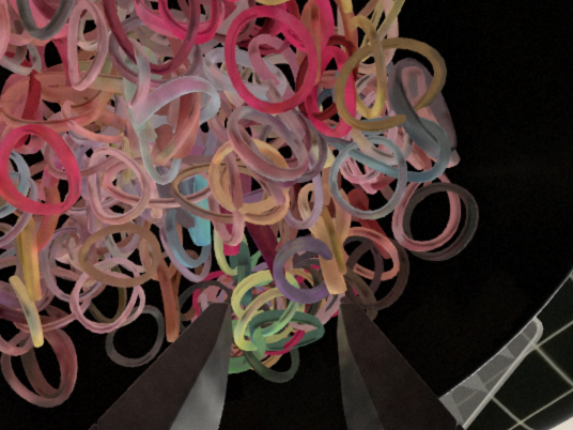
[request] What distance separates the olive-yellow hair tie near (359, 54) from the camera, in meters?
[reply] In camera coordinates, the olive-yellow hair tie near (359, 54) has a depth of 0.075 m.
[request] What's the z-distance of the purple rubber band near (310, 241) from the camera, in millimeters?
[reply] The camera sees the purple rubber band near (310, 241) at a depth of 96 mm.
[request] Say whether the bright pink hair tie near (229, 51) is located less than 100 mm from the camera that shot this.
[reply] yep
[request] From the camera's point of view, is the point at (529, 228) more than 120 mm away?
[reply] nope
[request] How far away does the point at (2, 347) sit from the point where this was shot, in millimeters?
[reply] Relative to the camera, the point at (2, 347) sits at a depth of 105 mm.
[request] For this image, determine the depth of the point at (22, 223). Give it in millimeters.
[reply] The z-distance from the camera to the point at (22, 223) is 93 mm.
